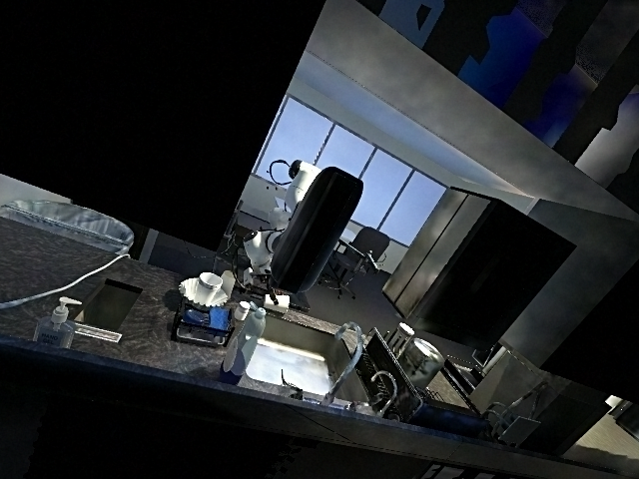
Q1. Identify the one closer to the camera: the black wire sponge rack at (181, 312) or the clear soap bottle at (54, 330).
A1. the clear soap bottle

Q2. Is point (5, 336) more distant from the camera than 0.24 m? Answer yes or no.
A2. yes

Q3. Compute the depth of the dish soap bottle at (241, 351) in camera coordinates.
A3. 0.766 m

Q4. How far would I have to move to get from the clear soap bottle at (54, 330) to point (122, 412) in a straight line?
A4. 0.250 m

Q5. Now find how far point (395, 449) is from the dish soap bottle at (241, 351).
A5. 0.618 m

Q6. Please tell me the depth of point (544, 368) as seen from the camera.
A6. 0.903 m

